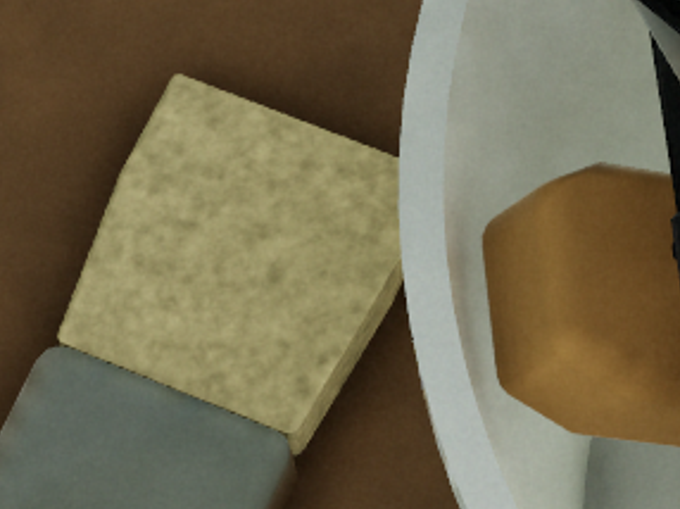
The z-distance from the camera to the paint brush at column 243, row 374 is 57.0 cm.
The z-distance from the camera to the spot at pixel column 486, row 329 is 47.6 cm.
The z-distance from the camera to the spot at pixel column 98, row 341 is 57.4 cm.
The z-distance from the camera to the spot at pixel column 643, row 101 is 54.1 cm.
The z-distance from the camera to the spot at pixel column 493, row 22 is 47.1 cm.
